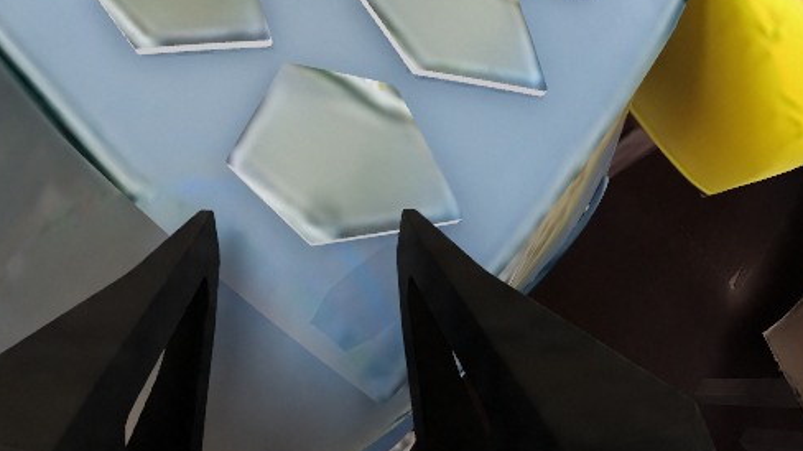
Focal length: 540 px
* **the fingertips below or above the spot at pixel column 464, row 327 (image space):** above
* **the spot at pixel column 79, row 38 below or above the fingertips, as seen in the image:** above
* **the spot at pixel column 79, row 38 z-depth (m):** 0.140
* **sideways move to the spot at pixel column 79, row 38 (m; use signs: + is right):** -0.066
